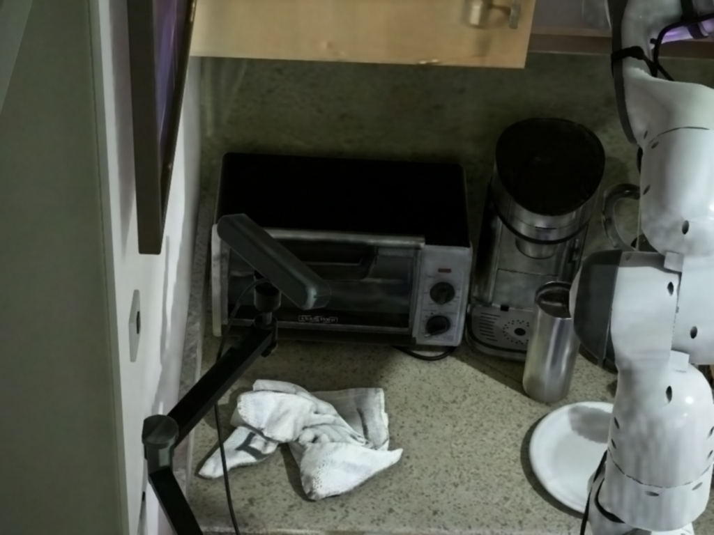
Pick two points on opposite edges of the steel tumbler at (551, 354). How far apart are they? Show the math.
Real span ≈ 19.7 cm
Endpoints: (545, 402), (562, 280)
Apparent span = √((562 - 545)² + (402 - 280)²) = 123 px
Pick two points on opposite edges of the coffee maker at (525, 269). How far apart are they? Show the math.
Real span ≈ 38.6 cm
Endpoints: (506, 359), (558, 117)
Apparent span = √((558 - 506)² + (359 - 117)²) = 248 px
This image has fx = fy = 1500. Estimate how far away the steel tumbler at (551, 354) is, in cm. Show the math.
Depth = focal length × real span / apparent span = 1500 × 19.7 / 123 = 240.2 cm
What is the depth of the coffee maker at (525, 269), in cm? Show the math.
Depth = focal length × real span / apparent span = 1500 × 38.6 / 248 = 233.5 cm
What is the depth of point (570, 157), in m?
2.240
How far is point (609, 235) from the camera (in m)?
2.245
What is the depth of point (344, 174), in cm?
235.5
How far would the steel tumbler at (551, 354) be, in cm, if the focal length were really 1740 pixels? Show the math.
Depth = focal length × real span / apparent span = 1740 × 19.7 / 123 = 278.7 cm
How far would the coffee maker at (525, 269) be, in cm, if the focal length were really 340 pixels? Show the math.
Depth = focal length × real span / apparent span = 340 × 38.6 / 248 = 52.9 cm
